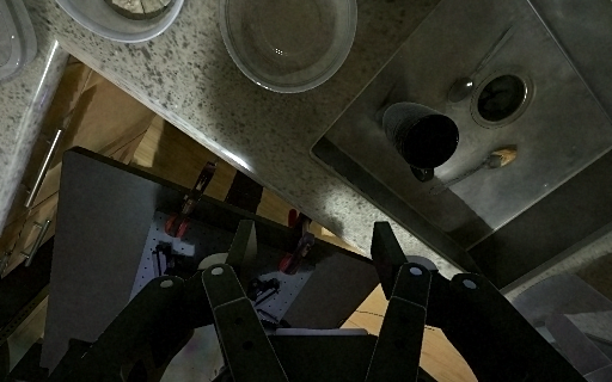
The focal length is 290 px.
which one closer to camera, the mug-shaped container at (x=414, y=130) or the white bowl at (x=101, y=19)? The white bowl
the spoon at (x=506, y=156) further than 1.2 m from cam No
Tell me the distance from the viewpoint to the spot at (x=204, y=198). Around 0.502 m
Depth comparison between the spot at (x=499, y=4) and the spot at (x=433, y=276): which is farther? The spot at (x=499, y=4)
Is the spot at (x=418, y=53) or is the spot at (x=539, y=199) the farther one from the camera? The spot at (x=539, y=199)
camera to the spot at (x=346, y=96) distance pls Around 0.403 m
